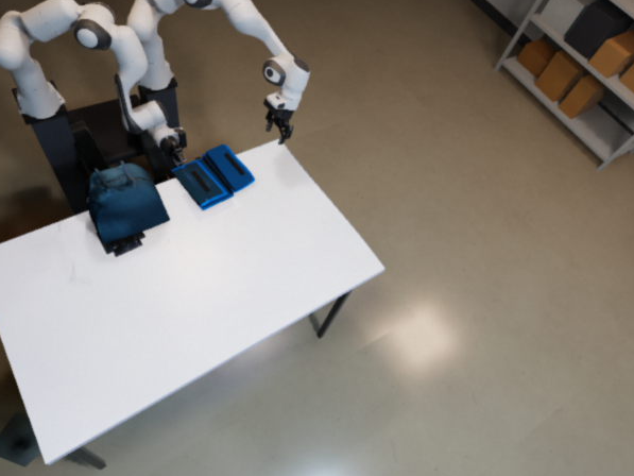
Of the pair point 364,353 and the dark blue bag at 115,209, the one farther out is point 364,353.
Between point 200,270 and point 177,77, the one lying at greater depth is point 177,77.
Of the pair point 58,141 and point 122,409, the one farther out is point 58,141.
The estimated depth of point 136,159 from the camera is 9.3 ft.
